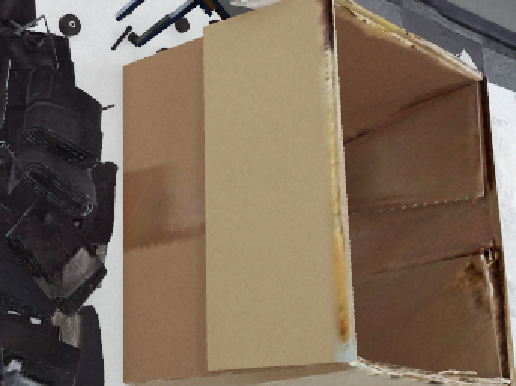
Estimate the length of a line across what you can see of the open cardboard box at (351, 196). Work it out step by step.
True size ~ 43.5 cm
Edges: (123, 196), (497, 196)
Size in the image = 497 - 123 = 374 px
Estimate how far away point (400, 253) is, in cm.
123.6
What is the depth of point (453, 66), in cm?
118.1
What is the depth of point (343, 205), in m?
0.937
